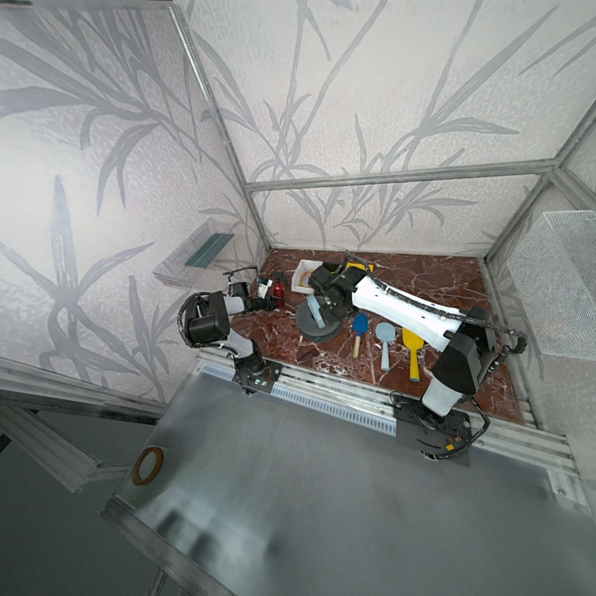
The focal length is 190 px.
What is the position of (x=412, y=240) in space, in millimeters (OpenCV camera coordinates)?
(595, -297, 1003)

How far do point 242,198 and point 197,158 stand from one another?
0.297m

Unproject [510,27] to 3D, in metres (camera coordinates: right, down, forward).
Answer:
(0.532, -0.677, 0.484)

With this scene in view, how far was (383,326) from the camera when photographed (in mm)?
802

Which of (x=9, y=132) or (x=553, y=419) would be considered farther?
(x=553, y=419)

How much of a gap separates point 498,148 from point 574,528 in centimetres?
104.3

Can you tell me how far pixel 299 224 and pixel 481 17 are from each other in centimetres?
84.0

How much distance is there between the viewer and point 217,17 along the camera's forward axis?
614mm

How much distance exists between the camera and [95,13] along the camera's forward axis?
0.467 m

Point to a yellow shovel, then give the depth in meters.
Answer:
(413, 343), 0.730 meters

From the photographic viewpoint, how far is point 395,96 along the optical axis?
0.632 meters

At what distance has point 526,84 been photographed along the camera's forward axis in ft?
1.771

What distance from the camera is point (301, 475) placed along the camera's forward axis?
0.576 meters

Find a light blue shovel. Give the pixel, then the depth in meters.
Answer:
(383, 334), 0.785 meters

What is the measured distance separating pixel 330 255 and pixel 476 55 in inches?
31.09

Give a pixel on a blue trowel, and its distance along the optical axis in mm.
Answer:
[361,322], 834 mm

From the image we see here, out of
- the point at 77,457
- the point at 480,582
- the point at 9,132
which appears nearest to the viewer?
the point at 9,132

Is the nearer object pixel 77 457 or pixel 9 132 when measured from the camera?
pixel 9 132

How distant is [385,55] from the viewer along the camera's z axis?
574 mm

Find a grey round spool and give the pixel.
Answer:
(309, 323)

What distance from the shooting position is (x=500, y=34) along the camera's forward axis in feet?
1.626
